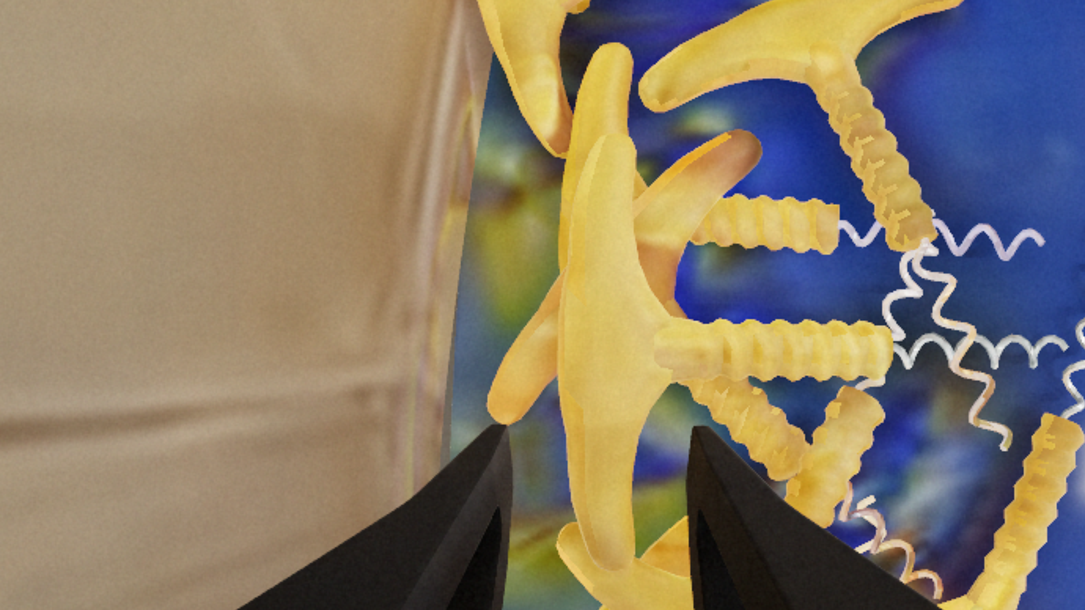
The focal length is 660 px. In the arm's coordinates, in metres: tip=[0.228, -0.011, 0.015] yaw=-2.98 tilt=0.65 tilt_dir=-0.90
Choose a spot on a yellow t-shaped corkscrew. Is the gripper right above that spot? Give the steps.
Yellow t-shaped corkscrew: at (634, 351)
Where the gripper would land: (621, 442)
Error right in the picture ≈ 0.005 m
Error up in the picture ≈ 0.017 m
Picture right, in the arm's axes = (cos(yaw), sin(yaw)) = (cos(-2.98), sin(-2.98)) = (-0.987, -0.161)
Picture up, in the arm's axes = (-sin(yaw), cos(yaw)) = (0.161, -0.987)
Move = error right · picture right + error up · picture up = 0.005 · (-0.987, -0.161) + 0.017 · (0.161, -0.987) = (-0.002, -0.018) m
New position = tip + move = (0.228, -0.011) + (-0.002, -0.018) = (0.226, -0.029) m
Length of the move = √((-0.002)² + (-0.018)²) = 0.018 m
Lined up (within 0.02 m)? 0.018 < 0.02, so yes
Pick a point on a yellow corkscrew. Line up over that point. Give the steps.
Yellow corkscrew: at (744, 219)
Where the gripper would land: (621, 442)
Error right in the picture ≈ 0.021 m
Error up in the picture ≈ 0.045 m
Picture right, in the arm's axes = (cos(yaw), sin(yaw)) = (cos(-2.98), sin(-2.98)) = (-0.987, -0.161)
Picture up, in the arm's axes = (-sin(yaw), cos(yaw)) = (0.161, -0.987)
Move = error right · picture right + error up · picture up = 0.021 · (-0.987, -0.161) + 0.045 · (0.161, -0.987) = (-0.013, -0.048) m
New position = tip + move = (0.228, -0.011) + (-0.013, -0.048) = (0.215, -0.059) m
Length of the move = √((-0.013)² + (-0.048)²) = 0.050 m
Lined up before the move (within 0.02 m)? 0.050 ≥ 0.02, so no
